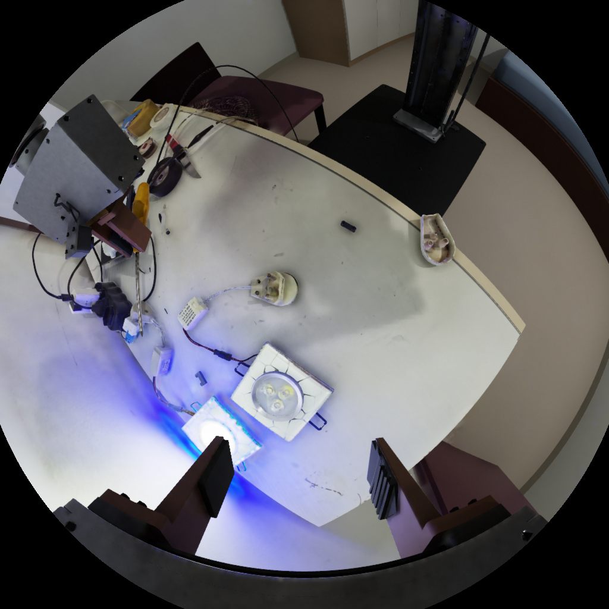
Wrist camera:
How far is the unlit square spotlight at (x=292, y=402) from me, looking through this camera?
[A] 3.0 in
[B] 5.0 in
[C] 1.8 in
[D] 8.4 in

D

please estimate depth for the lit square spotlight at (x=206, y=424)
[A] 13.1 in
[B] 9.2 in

B

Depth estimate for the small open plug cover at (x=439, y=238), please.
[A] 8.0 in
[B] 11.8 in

A

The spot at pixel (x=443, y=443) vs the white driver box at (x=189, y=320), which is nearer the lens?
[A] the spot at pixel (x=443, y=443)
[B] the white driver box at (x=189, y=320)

B

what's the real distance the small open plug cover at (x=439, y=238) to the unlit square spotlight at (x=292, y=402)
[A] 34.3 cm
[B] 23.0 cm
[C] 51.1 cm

B

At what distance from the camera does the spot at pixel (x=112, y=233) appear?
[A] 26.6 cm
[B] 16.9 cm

B

